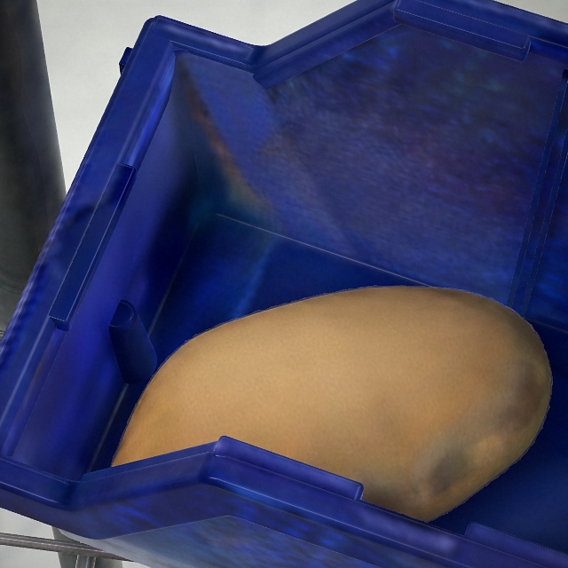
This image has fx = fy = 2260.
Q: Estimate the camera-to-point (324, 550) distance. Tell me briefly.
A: Somewhere near 53.4 centimeters.
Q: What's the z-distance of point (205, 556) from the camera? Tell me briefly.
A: Looks like 58.2 centimeters.
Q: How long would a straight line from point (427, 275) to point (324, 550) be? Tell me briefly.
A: approx 14.2 centimeters
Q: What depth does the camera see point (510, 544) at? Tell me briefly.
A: Depth: 48.9 centimeters.
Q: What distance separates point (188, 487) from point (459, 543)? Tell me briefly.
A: Estimated: 6.2 centimeters.
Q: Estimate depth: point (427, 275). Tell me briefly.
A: That's 65.7 centimeters.
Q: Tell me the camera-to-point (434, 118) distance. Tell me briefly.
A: It's roughly 58.7 centimeters from the lens.
